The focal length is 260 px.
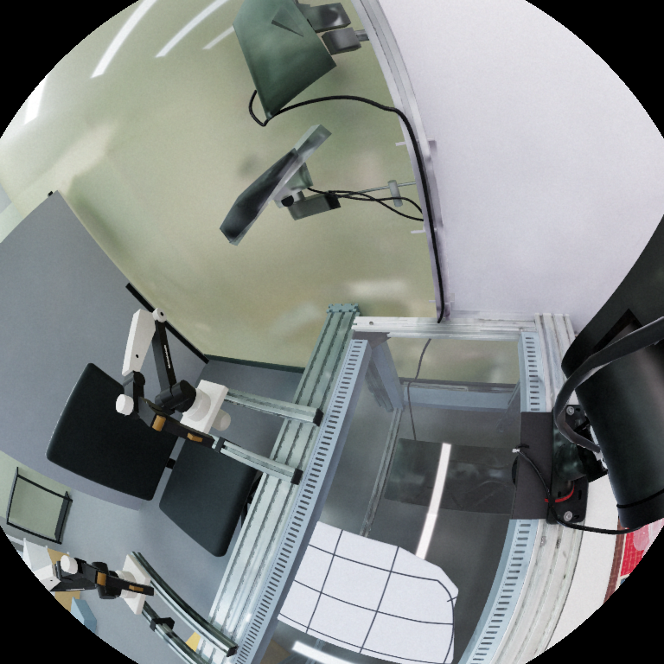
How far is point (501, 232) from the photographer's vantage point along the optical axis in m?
0.360

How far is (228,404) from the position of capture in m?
1.633

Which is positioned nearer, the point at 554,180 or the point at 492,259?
the point at 554,180

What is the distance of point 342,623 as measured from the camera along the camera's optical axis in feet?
0.749

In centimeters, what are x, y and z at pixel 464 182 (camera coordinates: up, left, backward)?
(22.6, -20.1, -32.2)

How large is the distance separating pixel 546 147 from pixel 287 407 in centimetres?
64.9

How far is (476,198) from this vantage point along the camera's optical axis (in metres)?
0.334

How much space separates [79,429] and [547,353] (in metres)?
1.385

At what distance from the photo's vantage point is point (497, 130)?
0.236 metres

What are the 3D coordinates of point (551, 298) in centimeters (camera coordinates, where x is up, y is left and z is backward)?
(6.9, -45.2, -41.2)

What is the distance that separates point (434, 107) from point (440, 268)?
10.99 inches

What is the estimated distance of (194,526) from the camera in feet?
2.402

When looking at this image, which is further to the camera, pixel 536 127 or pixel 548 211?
pixel 548 211

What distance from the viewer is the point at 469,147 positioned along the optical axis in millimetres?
275

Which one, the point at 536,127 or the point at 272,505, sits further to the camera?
the point at 272,505

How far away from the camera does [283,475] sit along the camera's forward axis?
426 mm

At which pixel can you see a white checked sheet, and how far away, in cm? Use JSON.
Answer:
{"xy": [396, 608], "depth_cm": 22.8}

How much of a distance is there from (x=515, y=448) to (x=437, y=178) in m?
0.438
